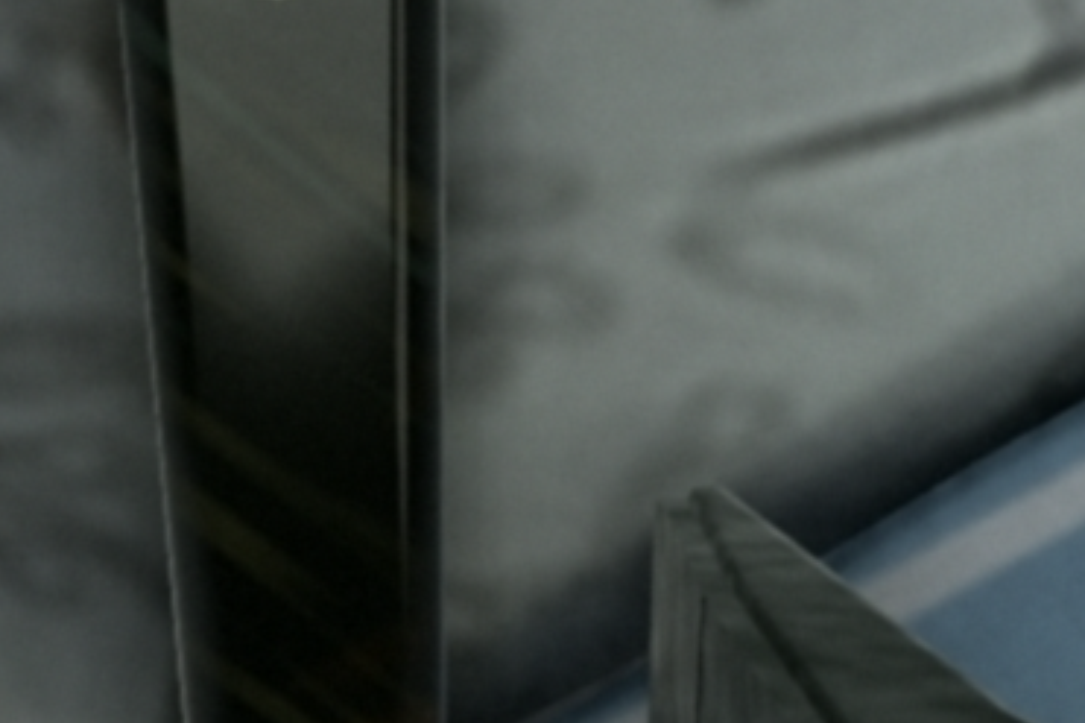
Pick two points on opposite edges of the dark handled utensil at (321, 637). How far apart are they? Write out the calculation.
Actual size: about 1.2 cm
Endpoints: (178, 638), (443, 637)
Size in the image = sqrt((443 - 178)^2 + (638 - 637)^2) = 265 px
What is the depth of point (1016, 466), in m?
0.099
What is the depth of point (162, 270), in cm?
8.7
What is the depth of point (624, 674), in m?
0.112
